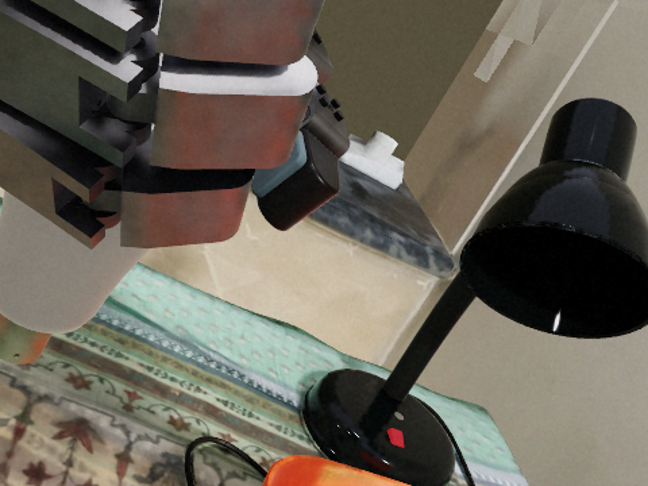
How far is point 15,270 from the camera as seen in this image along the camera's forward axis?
0.763 ft

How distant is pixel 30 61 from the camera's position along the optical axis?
144 millimetres

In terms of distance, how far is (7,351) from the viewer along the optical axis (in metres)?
0.258

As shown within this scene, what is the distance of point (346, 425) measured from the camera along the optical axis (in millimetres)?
622

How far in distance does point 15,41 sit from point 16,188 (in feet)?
0.155

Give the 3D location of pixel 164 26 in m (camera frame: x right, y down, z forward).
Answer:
(-0.029, -0.039, 0.129)

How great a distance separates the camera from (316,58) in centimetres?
26.8

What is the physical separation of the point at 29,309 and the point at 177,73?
131 mm

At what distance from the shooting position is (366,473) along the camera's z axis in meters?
0.405

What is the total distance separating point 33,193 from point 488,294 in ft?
1.347

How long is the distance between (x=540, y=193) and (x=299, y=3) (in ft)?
1.169

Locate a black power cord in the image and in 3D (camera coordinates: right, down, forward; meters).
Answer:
(186, 465), at (-0.097, 0.158, 0.509)

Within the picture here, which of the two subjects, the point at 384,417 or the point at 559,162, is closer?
the point at 559,162

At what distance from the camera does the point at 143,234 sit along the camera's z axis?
0.176 metres

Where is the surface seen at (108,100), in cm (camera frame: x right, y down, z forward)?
(-4.6, -3.0, 15.2)

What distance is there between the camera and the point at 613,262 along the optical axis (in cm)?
52.6

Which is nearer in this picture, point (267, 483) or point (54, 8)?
point (54, 8)

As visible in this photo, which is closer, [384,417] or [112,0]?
[112,0]

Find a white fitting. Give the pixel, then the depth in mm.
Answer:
(365,165), 2081 mm

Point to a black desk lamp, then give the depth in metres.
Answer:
(548,232), 0.550 metres
